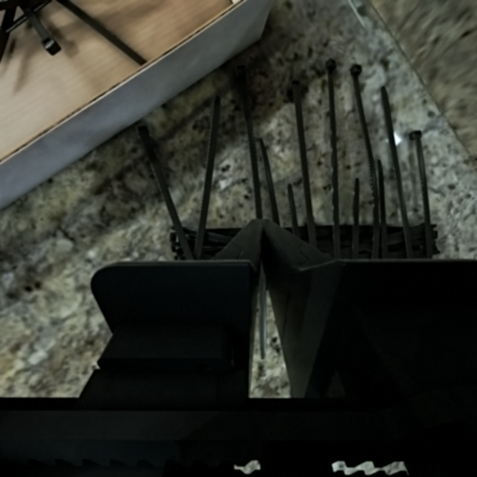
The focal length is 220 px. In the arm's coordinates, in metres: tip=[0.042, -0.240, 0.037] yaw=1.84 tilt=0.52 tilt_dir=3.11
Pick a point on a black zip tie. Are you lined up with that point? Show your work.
Black zip tie: at (177, 224)
Where the gripper would land: (243, 228)
Error right in the image: about -0.043 m
Error up in the image: about 0.003 m
Image right, in the arm's axes = (cos(yaw), sin(yaw)) = (cos(1.84), sin(1.84)) = (-0.266, 0.964)
Image up, in the arm's axes = (-sin(yaw), cos(yaw)) = (-0.964, -0.266)
Move = error right * image right + error up * image up = -0.043 * (-0.266, 0.964) + 0.003 * (-0.964, -0.266) = (0.009, -0.042) m
New position = tip + move = (0.042, -0.240) + (0.009, -0.042) = (0.051, -0.282) m
Distance to move = sqrt(0.009^2 + (-0.042)^2) = 0.043 m
Lined up (within 0.02 m)? 0.043 >= 0.02, so no
